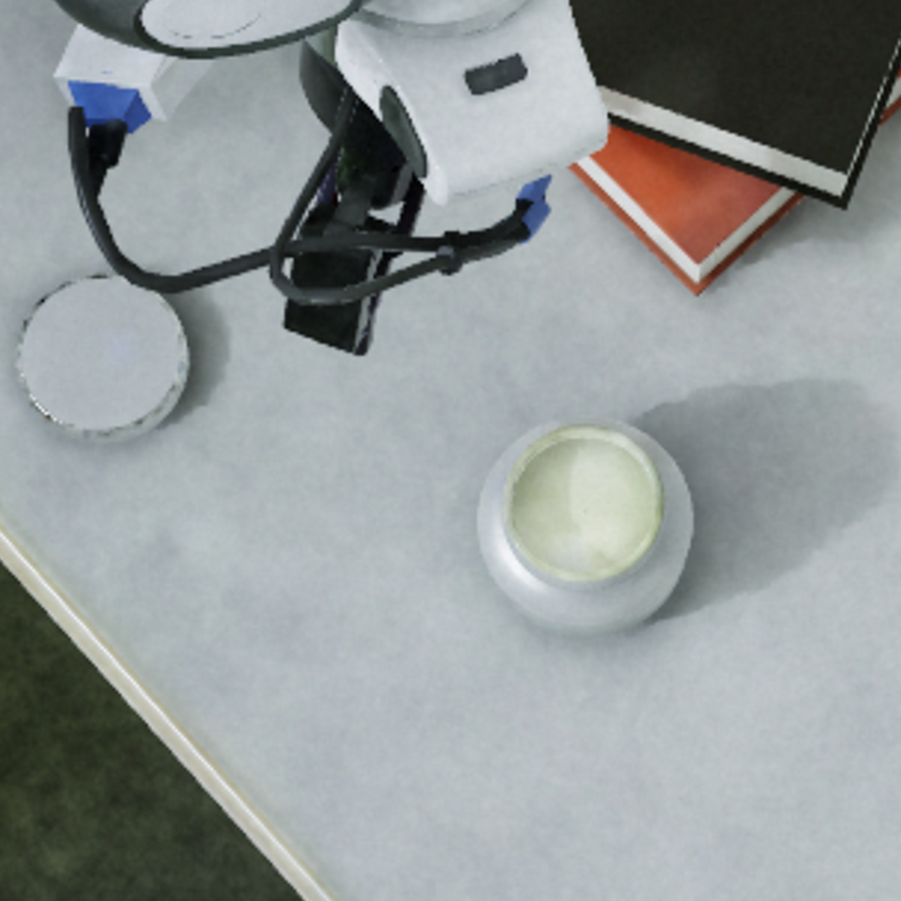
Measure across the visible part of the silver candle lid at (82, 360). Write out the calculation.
Real span ≈ 6.5 cm
Opposite edges: (14, 360), (189, 360)
Span in the image = 189 - 14 = 175 px
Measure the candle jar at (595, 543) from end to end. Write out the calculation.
Real span ≈ 8.2 cm
Opposite edges: (538, 427), (636, 624)
Span in the image = sqrt((636 - 538)^2 + (624 - 427)^2) = 220 px
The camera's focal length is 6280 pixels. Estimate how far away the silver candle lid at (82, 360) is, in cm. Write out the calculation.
Distance from the camera = focal length * real span / span in the image = 6280 * 6.5 / 175 = 233.3 cm
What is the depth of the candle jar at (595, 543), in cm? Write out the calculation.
Distance from the camera = focal length * real span / span in the image = 6280 * 8.2 / 220 = 234.1 cm
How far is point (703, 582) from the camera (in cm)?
236.5
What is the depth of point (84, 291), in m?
2.368
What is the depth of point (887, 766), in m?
2.350
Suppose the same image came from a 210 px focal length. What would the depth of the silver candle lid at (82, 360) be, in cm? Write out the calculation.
Distance from the camera = focal length * real span / span in the image = 210 * 6.5 / 175 = 7.8 cm
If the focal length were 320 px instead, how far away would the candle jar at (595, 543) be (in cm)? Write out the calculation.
Distance from the camera = focal length * real span / span in the image = 320 * 8.2 / 220 = 11.9 cm
